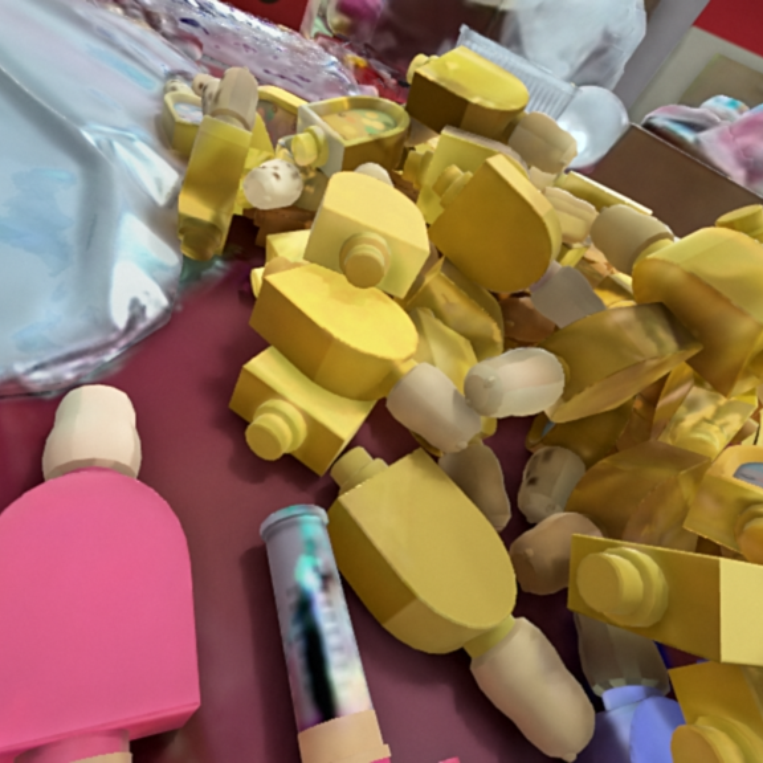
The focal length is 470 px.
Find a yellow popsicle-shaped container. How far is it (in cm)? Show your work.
Location: (403, 506)
Endpoints: (412, 647), (511, 562)
Apparent span = sqrt((511 - 412)**2 + (647 - 562)**2) = 130 px
Real span ~ 4.5 cm
Depth = focal length * real span / apparent span = 470 * 4.5 / 130 = 16.3 cm
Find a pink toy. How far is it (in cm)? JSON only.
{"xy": [82, 576], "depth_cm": 11.4}
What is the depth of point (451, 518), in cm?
17.2
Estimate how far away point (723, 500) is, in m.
0.179
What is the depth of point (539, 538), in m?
0.182
